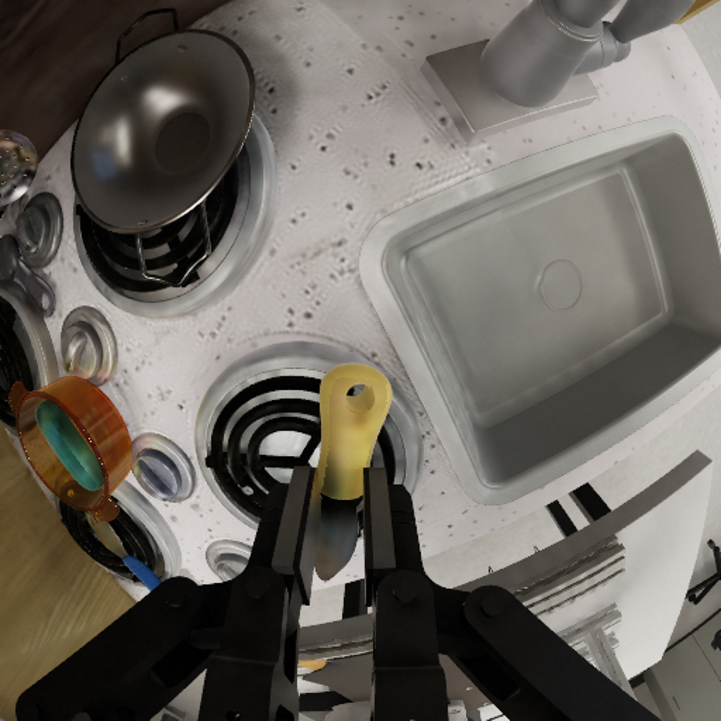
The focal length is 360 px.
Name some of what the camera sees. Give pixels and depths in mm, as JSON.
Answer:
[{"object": "yellow handled knife", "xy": [351, 435], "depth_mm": 100}, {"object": "dark grey metal container", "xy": [203, 90], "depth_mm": 125}, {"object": "stove knob", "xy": [151, 475], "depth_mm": 193}, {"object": "orange clear pot", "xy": [92, 402], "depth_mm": 167}]

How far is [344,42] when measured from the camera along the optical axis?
0.136 metres

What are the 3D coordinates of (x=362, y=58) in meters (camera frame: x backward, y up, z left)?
(-0.139, 0.158, -0.001)

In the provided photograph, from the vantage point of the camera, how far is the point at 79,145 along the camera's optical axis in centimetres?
10.9

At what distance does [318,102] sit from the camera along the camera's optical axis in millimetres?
147

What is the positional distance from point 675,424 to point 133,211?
137.6 centimetres

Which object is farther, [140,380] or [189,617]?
[140,380]

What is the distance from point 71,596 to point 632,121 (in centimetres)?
57.0

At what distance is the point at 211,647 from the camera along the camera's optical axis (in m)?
0.061

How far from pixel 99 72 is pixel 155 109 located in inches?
2.78

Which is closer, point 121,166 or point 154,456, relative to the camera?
point 121,166

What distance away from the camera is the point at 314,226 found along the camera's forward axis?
0.543 ft

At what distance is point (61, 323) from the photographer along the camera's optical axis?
18.3 cm

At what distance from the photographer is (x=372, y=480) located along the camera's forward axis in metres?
0.096

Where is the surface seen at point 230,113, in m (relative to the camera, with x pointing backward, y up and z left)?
(-0.128, 0.113, 0.060)

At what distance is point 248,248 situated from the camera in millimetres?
159

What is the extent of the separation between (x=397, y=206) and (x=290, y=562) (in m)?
0.155

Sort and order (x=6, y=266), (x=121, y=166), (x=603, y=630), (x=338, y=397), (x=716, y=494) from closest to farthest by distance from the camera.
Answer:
1. (x=338, y=397)
2. (x=121, y=166)
3. (x=6, y=266)
4. (x=603, y=630)
5. (x=716, y=494)
